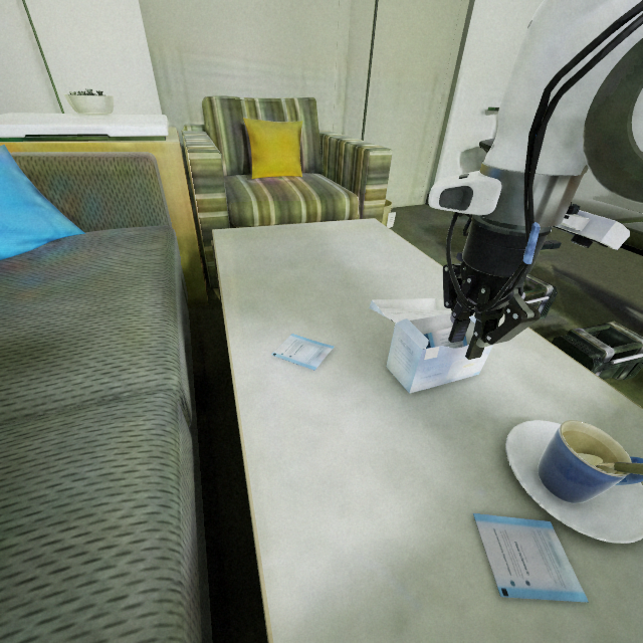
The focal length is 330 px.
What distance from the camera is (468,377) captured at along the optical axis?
0.51 m

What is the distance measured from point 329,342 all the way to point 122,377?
0.33 m

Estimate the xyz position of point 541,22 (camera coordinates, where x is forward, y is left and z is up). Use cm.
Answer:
(25.1, -16.9, 23.0)

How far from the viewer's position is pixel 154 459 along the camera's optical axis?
39.9 centimetres

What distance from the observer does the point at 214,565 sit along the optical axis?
0.68 metres

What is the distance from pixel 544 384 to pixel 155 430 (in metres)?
0.57

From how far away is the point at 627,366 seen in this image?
3.701 ft

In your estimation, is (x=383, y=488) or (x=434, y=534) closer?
(x=434, y=534)

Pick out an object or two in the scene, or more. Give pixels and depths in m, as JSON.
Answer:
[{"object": "tea sachet", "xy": [544, 576], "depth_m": 0.296}, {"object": "blue cup", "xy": [572, 475], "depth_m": 0.321}]

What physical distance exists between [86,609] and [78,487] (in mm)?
120

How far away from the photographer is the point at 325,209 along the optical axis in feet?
4.72

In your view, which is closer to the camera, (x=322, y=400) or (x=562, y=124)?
(x=562, y=124)

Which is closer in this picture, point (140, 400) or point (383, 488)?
point (383, 488)

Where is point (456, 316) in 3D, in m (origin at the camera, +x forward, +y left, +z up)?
(0.433, -0.180, 0.006)

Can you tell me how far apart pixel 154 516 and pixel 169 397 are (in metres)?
0.18

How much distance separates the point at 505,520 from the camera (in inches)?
13.10

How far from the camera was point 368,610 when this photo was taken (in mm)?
274

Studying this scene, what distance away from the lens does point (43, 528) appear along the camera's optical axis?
0.32 m
